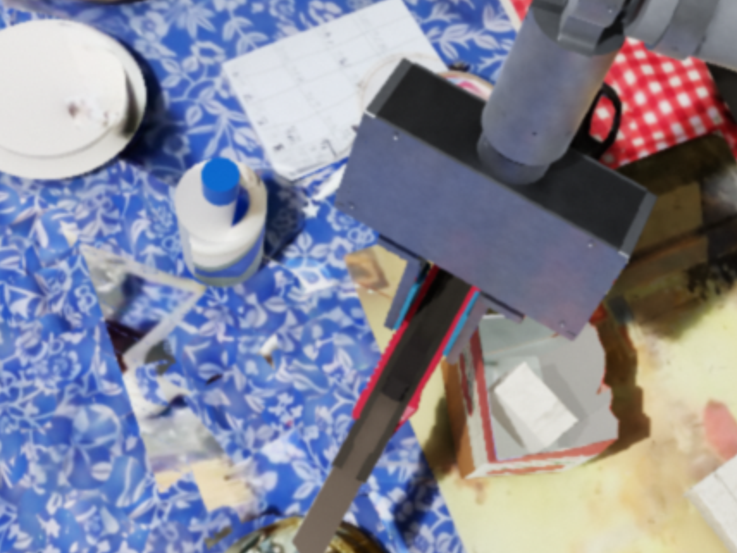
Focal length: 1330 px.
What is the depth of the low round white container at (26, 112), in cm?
101.2
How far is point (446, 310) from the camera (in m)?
0.780
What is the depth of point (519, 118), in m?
0.594
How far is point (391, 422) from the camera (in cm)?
74.0
